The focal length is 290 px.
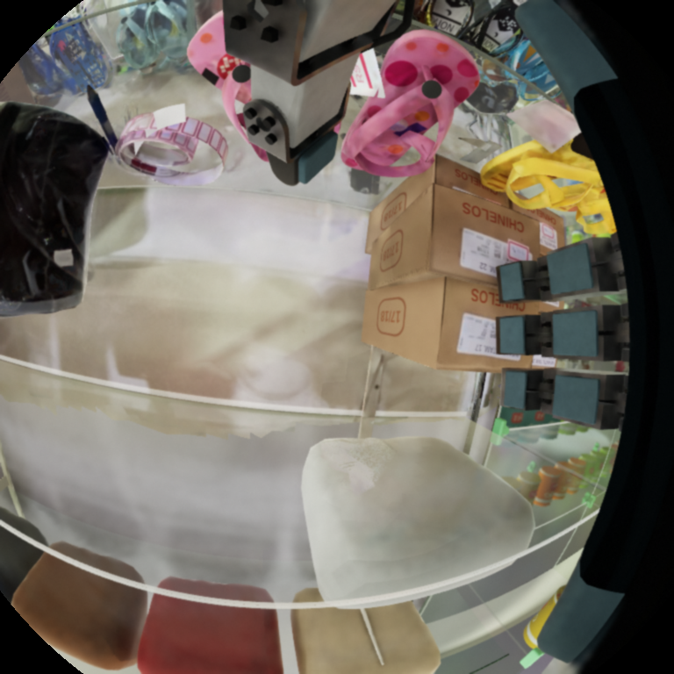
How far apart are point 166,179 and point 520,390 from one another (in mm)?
410

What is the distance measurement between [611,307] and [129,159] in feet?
1.346

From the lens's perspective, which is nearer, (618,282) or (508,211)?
(618,282)

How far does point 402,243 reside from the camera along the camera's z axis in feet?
0.732

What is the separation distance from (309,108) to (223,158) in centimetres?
22.2

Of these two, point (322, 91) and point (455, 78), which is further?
point (455, 78)

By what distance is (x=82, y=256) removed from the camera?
7.63 inches

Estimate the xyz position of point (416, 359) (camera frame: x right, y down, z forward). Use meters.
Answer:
(0.058, 0.016, 0.206)

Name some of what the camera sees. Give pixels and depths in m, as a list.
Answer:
- yellow sandal (526, 161): 0.158 m
- pink sandal (435, 73): 0.113 m
- pale pink tag (562, 124): 0.115 m

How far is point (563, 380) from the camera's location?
0.388 feet

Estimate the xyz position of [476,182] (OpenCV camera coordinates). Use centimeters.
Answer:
(13.5, -14.9, 23.2)

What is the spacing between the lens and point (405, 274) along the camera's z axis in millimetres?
212

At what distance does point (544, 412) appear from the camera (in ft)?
0.450

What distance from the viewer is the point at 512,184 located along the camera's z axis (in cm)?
21.6

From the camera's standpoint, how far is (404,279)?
0.214m

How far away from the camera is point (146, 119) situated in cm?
16.1

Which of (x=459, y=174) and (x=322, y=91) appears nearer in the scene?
(x=322, y=91)

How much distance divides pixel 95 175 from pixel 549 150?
40.4 cm
